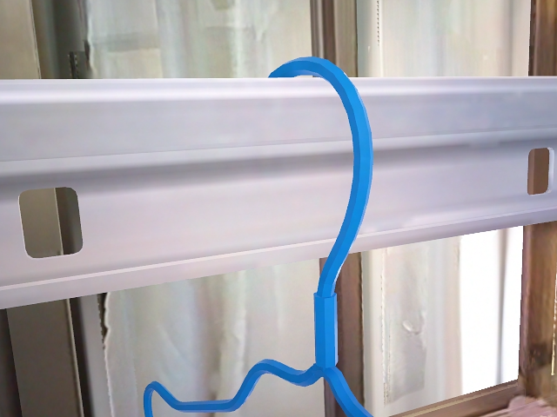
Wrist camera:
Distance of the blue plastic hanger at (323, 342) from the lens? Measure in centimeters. Close to 17.1 centimeters.
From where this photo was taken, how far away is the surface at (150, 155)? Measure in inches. 6.0 inches.
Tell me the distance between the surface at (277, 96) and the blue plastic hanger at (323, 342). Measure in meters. Just about 0.083 meters.
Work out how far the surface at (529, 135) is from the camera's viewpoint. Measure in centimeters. Depth: 20.6 centimeters.
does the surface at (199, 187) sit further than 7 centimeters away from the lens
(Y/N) Y
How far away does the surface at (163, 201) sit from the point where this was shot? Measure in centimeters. The surface at (163, 201) sits about 15.6 centimeters away.
